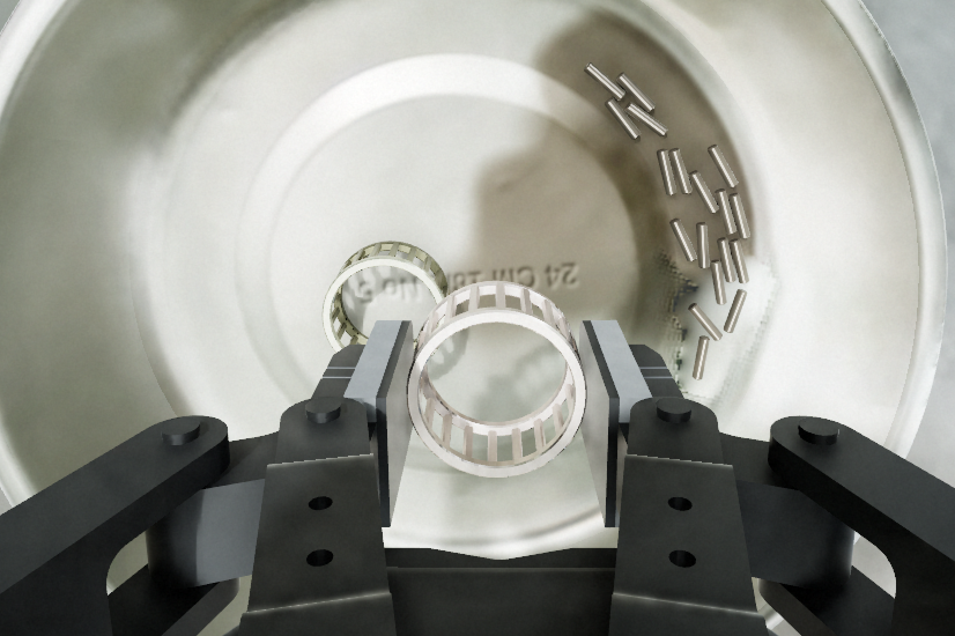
<question>Not the length, the width: how wide is the needle roller cage ring at (569, 350), in cm?</question>
<answer>roughly 3.3 centimeters</answer>
